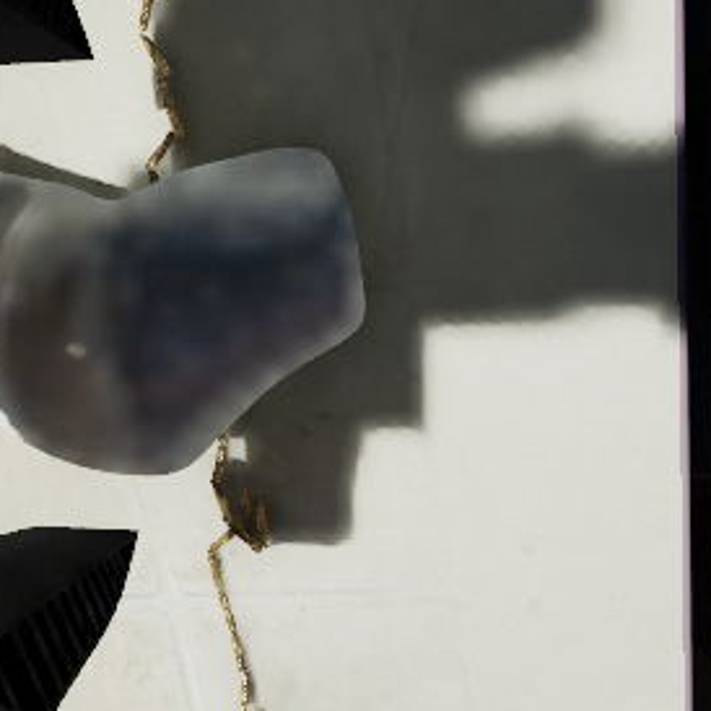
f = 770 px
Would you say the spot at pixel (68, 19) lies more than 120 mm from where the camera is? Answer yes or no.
Yes
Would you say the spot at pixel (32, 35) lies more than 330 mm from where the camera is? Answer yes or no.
No
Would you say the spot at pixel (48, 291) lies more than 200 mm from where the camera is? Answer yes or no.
No
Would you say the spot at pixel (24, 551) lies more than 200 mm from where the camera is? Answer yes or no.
No
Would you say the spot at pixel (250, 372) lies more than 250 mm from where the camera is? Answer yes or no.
No
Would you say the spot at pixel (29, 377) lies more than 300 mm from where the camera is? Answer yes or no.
No
